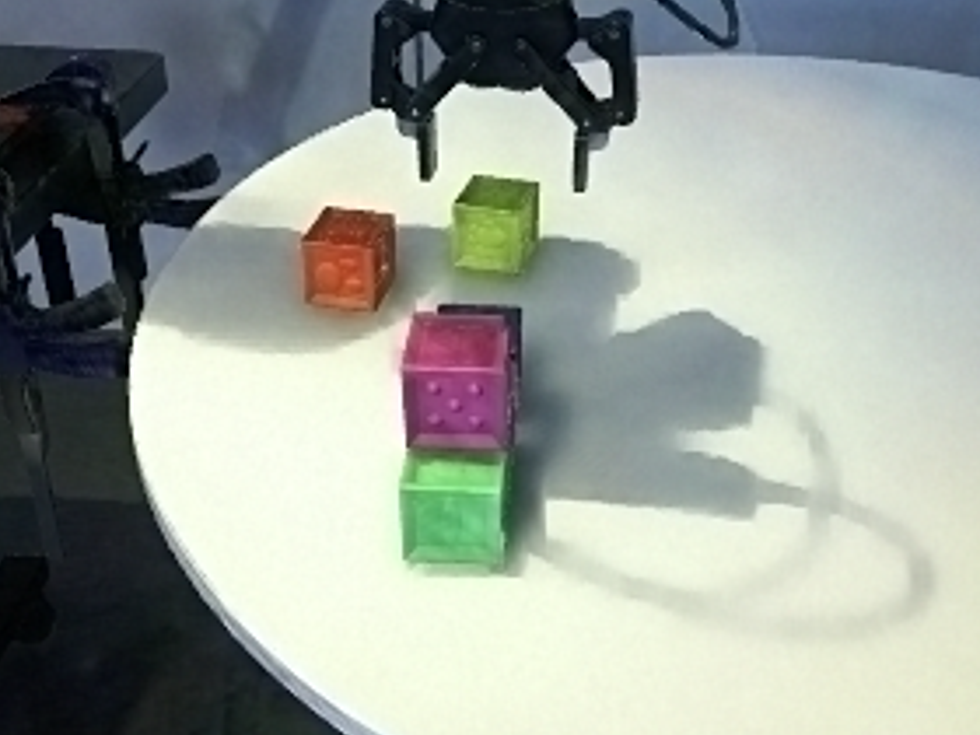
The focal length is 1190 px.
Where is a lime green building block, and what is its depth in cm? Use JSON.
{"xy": [505, 229], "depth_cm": 88.4}
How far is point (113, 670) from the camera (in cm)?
152.2
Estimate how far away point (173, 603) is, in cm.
162.0
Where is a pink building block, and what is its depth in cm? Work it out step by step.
Pixel: (467, 407)
Endpoints: (455, 315), (455, 451)
Size in the image = 451 - 315 = 136 px
True size: about 7.3 cm
Distance from the camera = focal length * true size / size in the image = 1190 * 7.3 / 136 = 63.9 cm
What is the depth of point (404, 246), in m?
0.936
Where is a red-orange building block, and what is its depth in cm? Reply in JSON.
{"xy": [358, 243], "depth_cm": 83.5}
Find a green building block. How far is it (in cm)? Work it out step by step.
Pixel: (460, 488)
Endpoints: (453, 452), (453, 563)
Size in the image = 563 - 452 = 111 px
True size: about 6.0 cm
Distance from the camera = focal length * true size / size in the image = 1190 * 6.0 / 111 = 64.3 cm
